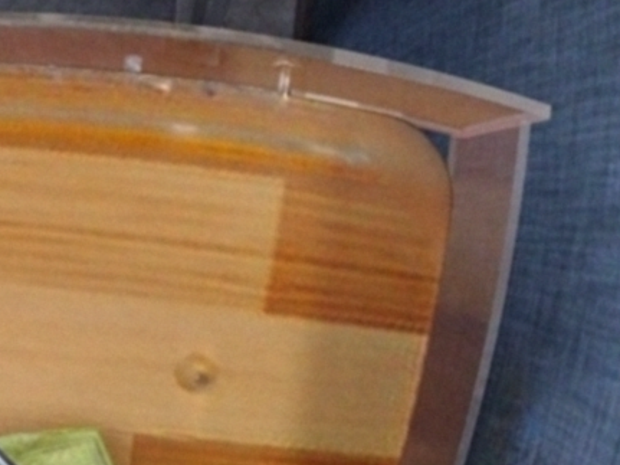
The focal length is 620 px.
* **the surface at [563, 354] camera range:** 7.5 inches
* **the surface at [171, 124] camera range:** 5.2 inches
* **camera range to the surface at [19, 449]:** 4.8 inches
